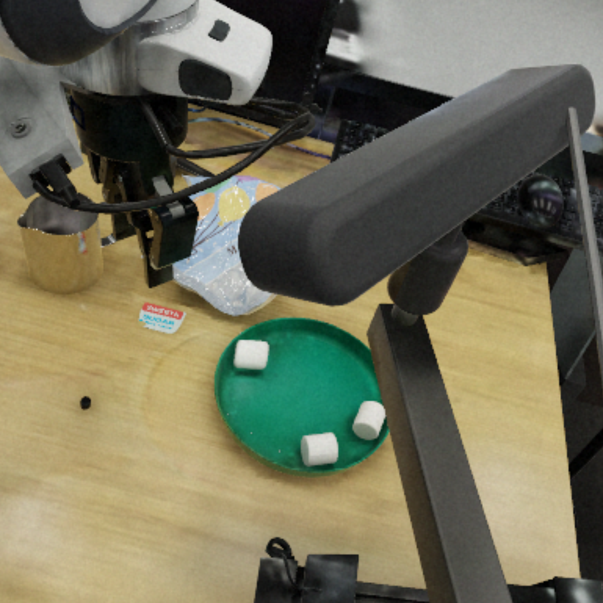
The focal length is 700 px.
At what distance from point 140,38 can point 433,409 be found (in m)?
0.260

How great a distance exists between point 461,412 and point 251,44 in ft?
1.566

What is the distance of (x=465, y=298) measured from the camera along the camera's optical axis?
87.2 cm

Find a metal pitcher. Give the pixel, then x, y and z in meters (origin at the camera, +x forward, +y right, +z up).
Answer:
(50, 248), at (0.703, -0.251, 0.054)

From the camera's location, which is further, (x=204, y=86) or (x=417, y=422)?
(x=204, y=86)

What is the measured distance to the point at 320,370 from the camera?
0.747 metres

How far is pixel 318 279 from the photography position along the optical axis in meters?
0.188

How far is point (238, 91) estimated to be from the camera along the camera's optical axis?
1.325 ft

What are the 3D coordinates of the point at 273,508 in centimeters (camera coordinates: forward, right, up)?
(63.8, -2.5, -18.5)

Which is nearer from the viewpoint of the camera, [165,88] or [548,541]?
[165,88]

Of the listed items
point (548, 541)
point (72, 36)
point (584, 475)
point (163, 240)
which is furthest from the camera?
point (584, 475)

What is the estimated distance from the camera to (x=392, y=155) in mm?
217

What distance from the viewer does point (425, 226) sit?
0.215 metres

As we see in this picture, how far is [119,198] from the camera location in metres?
0.549

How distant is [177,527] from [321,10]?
603mm

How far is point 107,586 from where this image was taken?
567 mm

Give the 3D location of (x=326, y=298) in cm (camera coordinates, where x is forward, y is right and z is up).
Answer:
(19.2, 0.7, 0.1)

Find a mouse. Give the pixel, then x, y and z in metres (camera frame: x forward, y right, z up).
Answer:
[545, 198], at (0.876, 0.309, 0.131)

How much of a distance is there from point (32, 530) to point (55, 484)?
42 millimetres
